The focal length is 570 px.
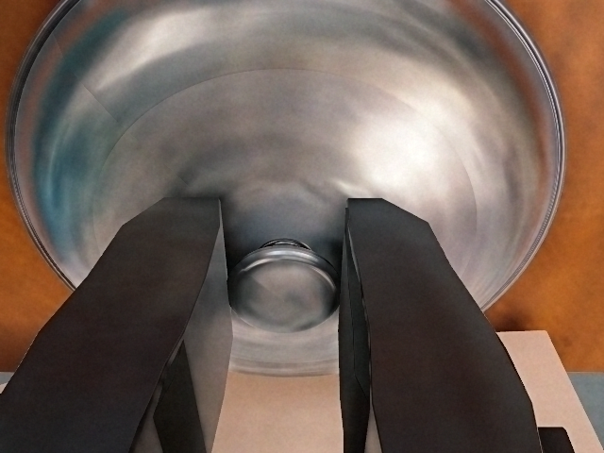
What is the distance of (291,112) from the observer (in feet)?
0.255

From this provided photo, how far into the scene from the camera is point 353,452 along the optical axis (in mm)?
62

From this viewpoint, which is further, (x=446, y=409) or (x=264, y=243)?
(x=264, y=243)

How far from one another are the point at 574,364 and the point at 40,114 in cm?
14.4

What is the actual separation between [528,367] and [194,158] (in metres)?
0.094

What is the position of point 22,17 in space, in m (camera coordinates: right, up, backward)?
(-0.047, 0.035, -0.097)

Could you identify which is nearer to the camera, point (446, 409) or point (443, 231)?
point (446, 409)

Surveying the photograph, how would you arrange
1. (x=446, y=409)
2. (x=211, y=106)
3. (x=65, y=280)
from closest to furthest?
1. (x=446, y=409)
2. (x=211, y=106)
3. (x=65, y=280)

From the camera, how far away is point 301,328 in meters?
0.089

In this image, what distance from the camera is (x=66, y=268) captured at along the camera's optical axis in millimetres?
102

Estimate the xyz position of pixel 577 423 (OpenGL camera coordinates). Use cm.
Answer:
(5.8, -4.1, -12.0)

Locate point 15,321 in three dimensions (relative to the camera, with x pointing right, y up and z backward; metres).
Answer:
(-0.072, -0.024, -0.144)

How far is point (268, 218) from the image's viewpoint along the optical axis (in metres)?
0.086

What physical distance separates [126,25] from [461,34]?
0.145ft

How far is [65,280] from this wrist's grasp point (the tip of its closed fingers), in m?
0.049

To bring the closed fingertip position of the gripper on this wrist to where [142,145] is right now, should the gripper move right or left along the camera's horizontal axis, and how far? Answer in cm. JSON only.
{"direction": "left", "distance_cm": 2.0}

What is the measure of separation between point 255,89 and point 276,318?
0.034 meters

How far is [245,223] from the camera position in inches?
3.41

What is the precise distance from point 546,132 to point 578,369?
94 mm

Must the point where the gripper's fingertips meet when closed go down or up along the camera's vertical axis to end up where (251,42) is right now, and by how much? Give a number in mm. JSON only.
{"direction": "up", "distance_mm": 29}

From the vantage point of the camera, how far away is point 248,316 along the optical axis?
8.8cm

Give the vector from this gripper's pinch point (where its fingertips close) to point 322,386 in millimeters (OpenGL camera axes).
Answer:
(8, -33, -45)

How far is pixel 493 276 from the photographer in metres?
0.102

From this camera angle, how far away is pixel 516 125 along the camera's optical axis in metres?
0.084

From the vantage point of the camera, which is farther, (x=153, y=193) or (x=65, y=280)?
(x=65, y=280)

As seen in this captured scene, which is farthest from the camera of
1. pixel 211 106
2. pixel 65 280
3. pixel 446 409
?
pixel 65 280

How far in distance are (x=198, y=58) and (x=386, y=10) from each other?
0.025 meters
